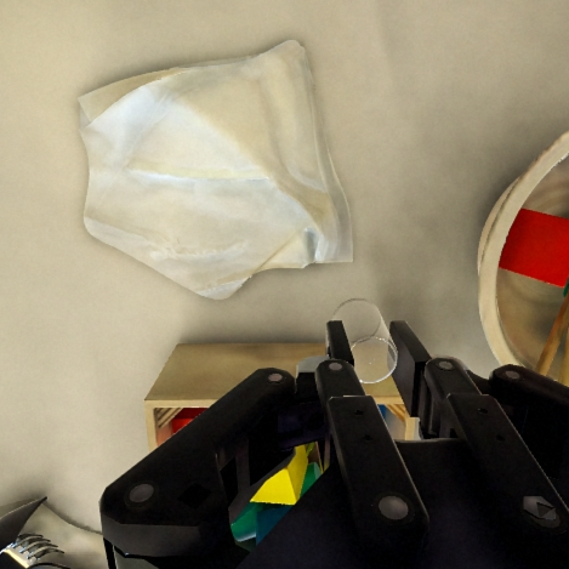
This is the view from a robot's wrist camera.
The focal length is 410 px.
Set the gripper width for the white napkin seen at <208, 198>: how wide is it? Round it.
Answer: Just about 0.14 m.
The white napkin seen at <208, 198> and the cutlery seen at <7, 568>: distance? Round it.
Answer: About 0.29 m.
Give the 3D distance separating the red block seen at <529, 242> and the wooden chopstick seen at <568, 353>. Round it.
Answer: About 0.06 m, straight-line.
